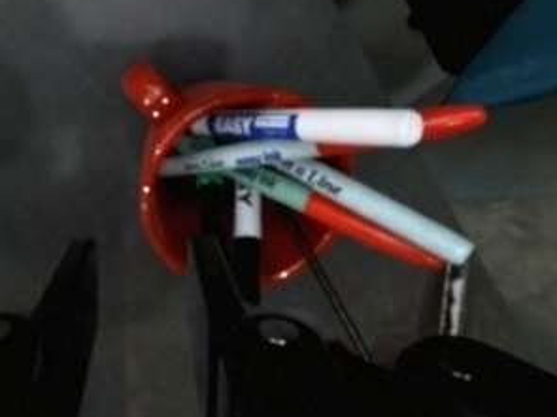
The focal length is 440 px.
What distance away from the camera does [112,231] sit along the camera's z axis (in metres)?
0.262

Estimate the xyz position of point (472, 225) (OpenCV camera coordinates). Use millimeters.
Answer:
(316, 22, 917)

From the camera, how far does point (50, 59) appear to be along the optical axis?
0.208 m

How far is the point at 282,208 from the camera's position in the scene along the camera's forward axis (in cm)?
21.9

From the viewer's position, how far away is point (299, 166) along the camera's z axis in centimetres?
20.2

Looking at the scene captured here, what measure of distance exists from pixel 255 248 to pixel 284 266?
0.060ft

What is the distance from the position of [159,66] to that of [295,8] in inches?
3.20

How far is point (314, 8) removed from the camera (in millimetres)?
250

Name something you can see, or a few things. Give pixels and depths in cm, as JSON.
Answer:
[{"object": "black rod", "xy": [303, 246], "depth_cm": 21.3}, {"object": "green red marker", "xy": [310, 206], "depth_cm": 20.3}]

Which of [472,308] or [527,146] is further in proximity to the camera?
[527,146]

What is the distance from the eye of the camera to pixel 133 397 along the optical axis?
0.320 metres

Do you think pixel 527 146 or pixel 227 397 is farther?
pixel 527 146

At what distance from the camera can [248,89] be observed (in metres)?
0.175

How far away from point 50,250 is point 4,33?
13.2cm

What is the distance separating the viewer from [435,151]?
3.654 ft

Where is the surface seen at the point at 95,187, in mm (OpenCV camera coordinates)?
(-110, -12, 246)

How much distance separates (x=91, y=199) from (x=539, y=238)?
770mm

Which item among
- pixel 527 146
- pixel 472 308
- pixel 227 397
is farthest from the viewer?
pixel 527 146
